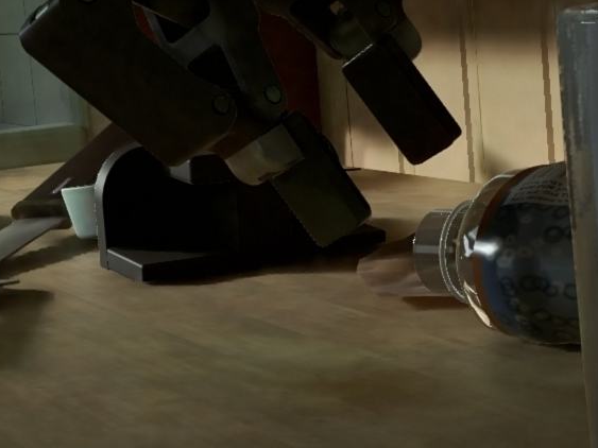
Work out how far pixel (23,144) is from the camera's viewpoint. (Unit: inches)
=> 61.4 in
Find the depth of pixel (113,368). (Unit: inches)
=> 20.5 in
Depth reading at pixel (189,282) (inches)?
=> 25.9 in
Figure out whether pixel (410,314) or pixel (342,103) is nearer the camera.
=> pixel (410,314)
From where this photo was taken, how far away is pixel (529,381) (inches)?
=> 18.1 in
